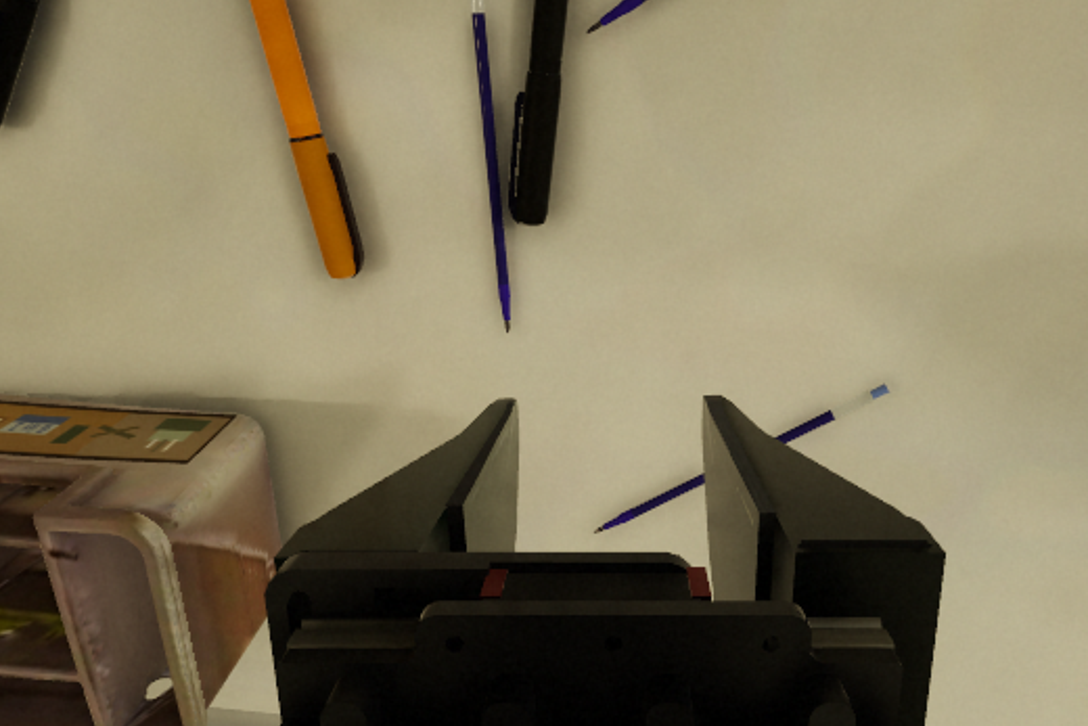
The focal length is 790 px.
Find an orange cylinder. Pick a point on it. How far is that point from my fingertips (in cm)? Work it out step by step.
Where the fingertips would meet: pixel (613, 446), depth ≈ 19.5 cm
Orange cylinder: pixel (333, 189), depth ≈ 27.4 cm
Ahead = object depth - fingertip depth = 27.4 - 19.5 = 7.9 cm
Right of the fingertips ≈ -9.6 cm
Down from the fingertips ≈ -8.2 cm
Distance = √(ahead² + right² + down²) = √(7.9² + (-9.6)² + (-8.2)²) = 14.9 cm
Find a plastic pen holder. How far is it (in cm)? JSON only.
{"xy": [141, 534], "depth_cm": 24.5}
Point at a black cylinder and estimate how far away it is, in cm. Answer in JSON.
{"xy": [1, 76], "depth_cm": 26.3}
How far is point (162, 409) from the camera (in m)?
0.320
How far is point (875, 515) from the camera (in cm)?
12.8
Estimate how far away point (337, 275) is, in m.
0.283
